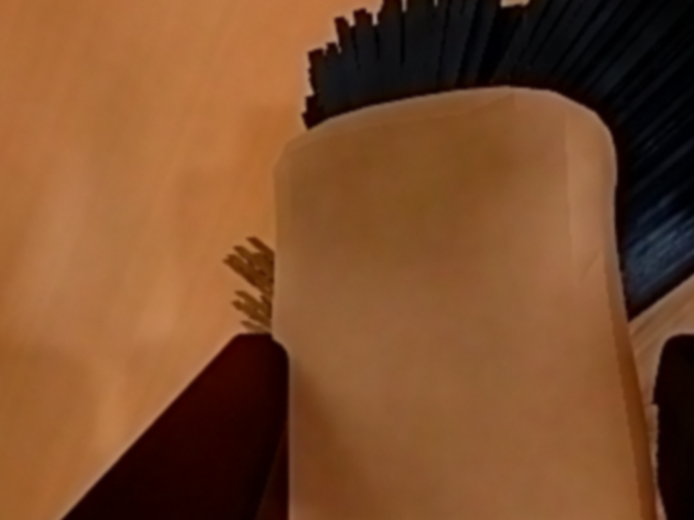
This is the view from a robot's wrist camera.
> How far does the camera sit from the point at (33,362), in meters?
That's 0.173 m.
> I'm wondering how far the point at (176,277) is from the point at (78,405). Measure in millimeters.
It comes to 28 mm.
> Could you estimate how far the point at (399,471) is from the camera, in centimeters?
The point at (399,471) sits about 8.0 cm away.
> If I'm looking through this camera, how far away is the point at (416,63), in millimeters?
Maybe 94 mm.
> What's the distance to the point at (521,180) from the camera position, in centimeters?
Roughly 7.2 cm from the viewpoint.
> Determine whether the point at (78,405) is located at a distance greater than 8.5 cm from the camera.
yes
